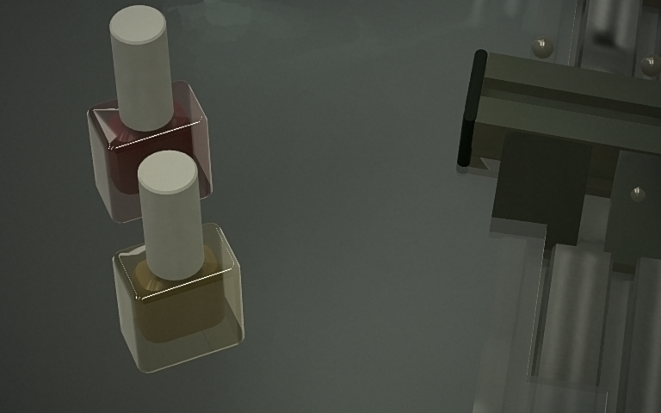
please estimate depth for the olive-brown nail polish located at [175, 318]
~637 millimetres
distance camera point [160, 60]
~651 millimetres
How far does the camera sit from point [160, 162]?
~612 millimetres
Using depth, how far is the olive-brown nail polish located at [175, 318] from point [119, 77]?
~70 millimetres
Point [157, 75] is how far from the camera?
~654 millimetres
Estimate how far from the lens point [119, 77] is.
~656 millimetres
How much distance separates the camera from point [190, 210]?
~613 millimetres
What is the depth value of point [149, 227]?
~618 millimetres
